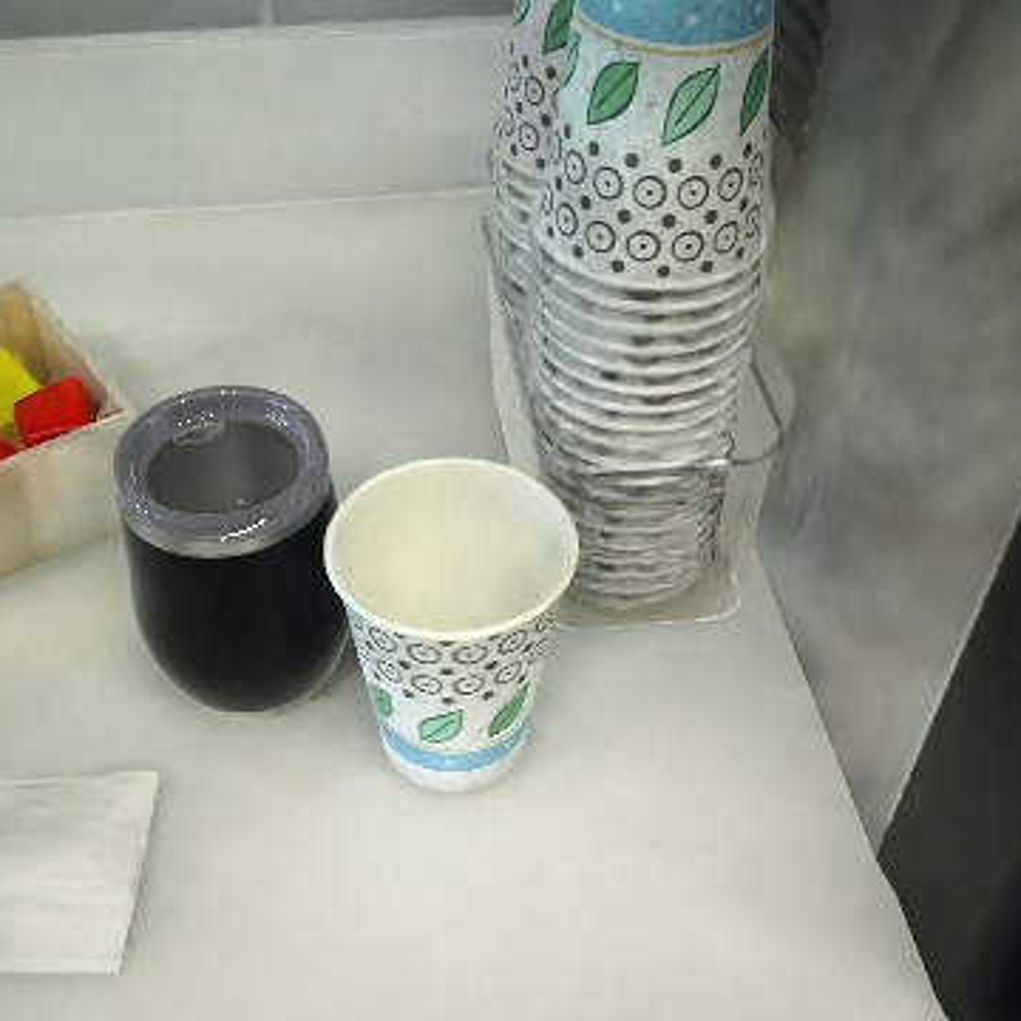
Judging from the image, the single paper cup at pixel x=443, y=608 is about 12.5cm long.
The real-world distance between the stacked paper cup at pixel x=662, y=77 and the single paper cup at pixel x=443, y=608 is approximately 22.8cm.
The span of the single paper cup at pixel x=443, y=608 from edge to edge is 8.2cm.
